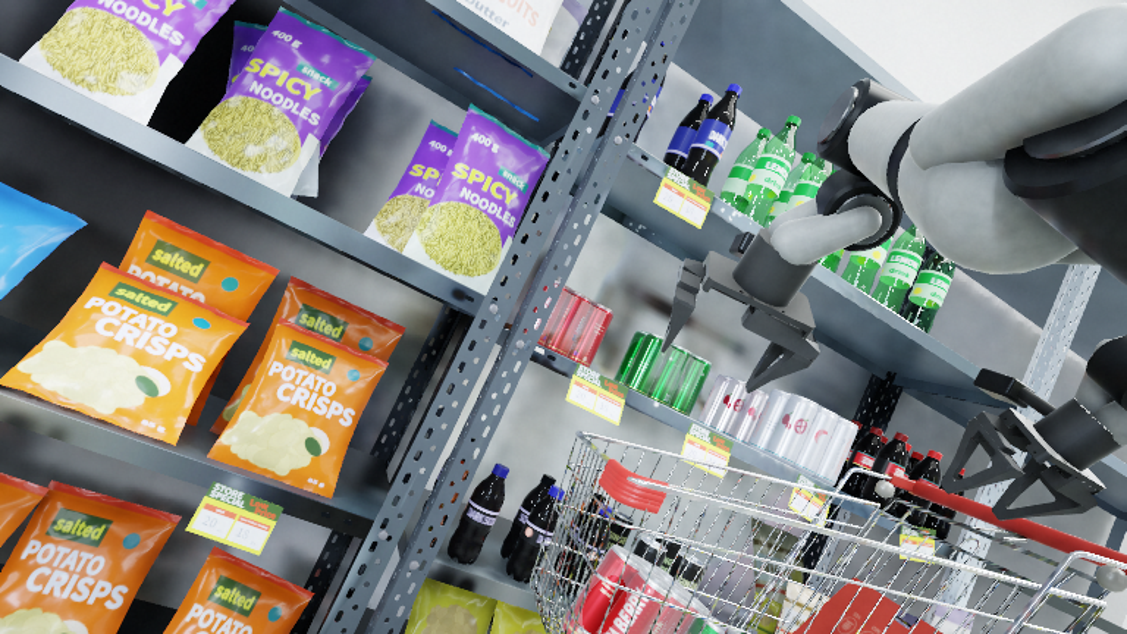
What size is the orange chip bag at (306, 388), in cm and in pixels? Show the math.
Physical size: about 23.0 cm
Edge pixels: (269, 476), (328, 338)
Apparent size = sqrt((328 - 269)^2 + (476 - 338)^2) = 150 px
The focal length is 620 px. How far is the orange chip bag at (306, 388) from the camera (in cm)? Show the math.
Distance from the camera = focal length * physical size / apparent size = 620 * 23.0 / 150 = 95.1 cm
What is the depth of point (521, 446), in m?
1.436
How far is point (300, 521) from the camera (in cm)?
128.7
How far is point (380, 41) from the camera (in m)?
1.236
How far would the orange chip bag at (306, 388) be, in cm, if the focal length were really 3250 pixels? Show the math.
Distance from the camera = focal length * physical size / apparent size = 3250 * 23.0 / 150 = 498.3 cm
